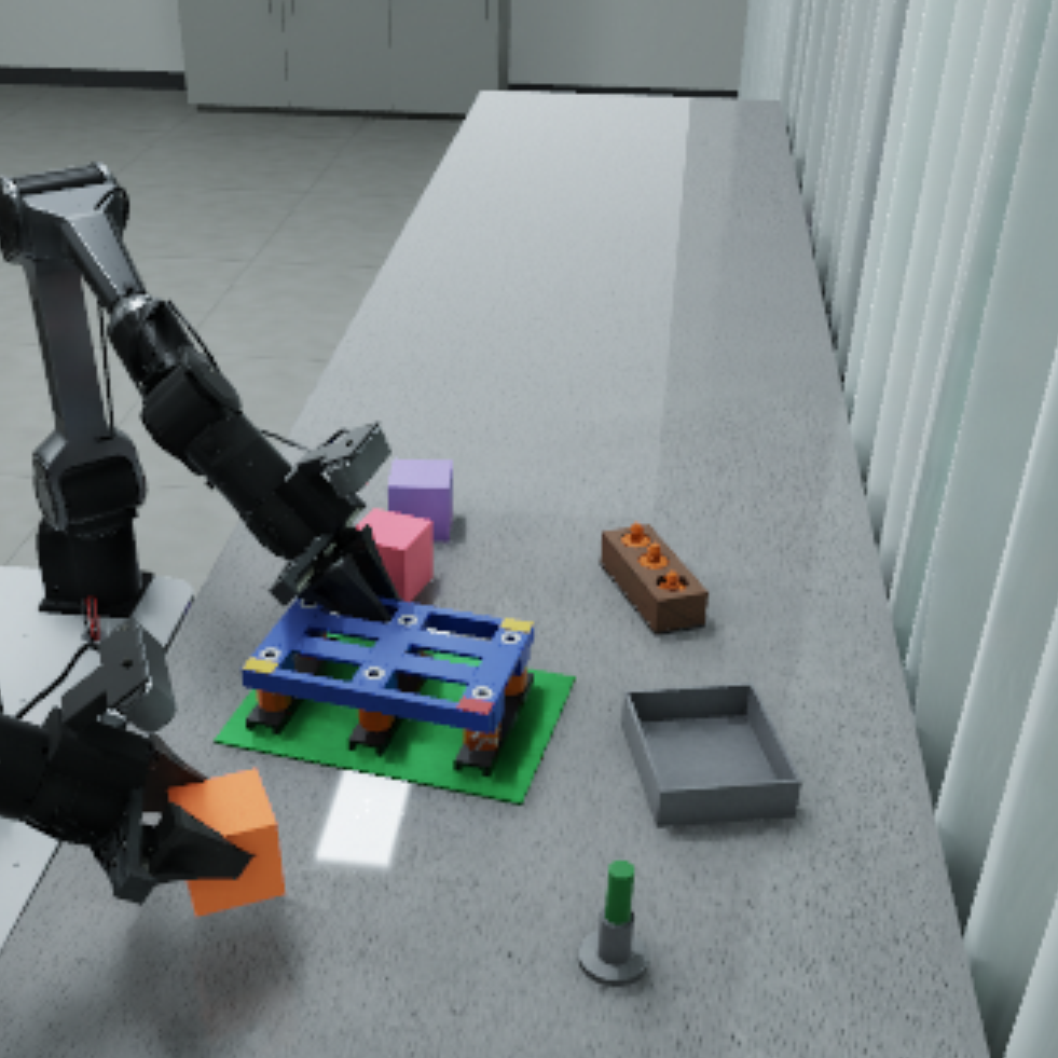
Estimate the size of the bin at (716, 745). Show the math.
True size ≈ 11.3 cm
Opposite edges: (634, 759), (785, 748)
Apparent size = √((785 - 634)² + (759 - 748)²) = 151 px
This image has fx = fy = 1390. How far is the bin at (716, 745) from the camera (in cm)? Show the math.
Distance from the camera = focal length · true size / apparent size = 1390 · 11.3 / 151 = 104.0 cm
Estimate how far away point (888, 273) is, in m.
1.456
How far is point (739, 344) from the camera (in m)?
1.774
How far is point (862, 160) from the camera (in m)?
1.866
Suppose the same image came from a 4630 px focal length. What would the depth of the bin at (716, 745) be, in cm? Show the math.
Distance from the camera = focal length · true size / apparent size = 4630 · 11.3 / 151 = 346.5 cm
